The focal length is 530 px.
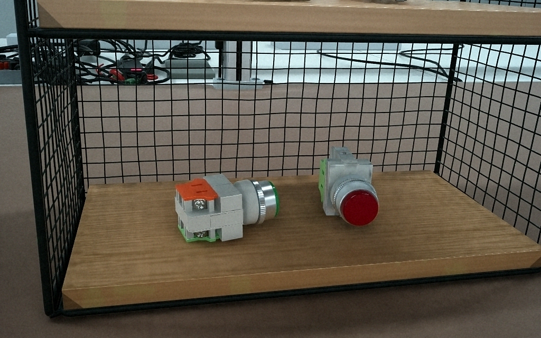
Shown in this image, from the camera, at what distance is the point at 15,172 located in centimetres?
48.0

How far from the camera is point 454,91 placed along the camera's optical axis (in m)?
0.929

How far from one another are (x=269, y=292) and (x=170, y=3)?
6.44 inches

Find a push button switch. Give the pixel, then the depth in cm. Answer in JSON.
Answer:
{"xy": [351, 197], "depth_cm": 33.1}

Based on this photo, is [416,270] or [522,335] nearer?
[522,335]

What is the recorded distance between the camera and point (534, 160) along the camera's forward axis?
570mm

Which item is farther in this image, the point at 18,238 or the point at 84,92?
the point at 84,92

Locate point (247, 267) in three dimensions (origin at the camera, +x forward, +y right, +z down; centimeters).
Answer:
(30.2, -1.3, 5.6)

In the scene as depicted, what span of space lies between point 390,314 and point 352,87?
2.234ft

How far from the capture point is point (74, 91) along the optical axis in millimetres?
380

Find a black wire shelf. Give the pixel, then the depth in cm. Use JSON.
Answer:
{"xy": [430, 226], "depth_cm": 36.2}

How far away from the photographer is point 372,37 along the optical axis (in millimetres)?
264

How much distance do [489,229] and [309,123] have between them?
0.351 m

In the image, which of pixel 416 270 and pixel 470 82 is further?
pixel 470 82

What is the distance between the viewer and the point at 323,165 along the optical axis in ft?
1.251

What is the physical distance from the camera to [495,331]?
0.927 feet

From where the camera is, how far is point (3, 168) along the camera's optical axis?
488 mm

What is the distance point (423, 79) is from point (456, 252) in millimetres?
806

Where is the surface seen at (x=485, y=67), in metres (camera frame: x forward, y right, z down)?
(0.398, 0.161, -0.076)
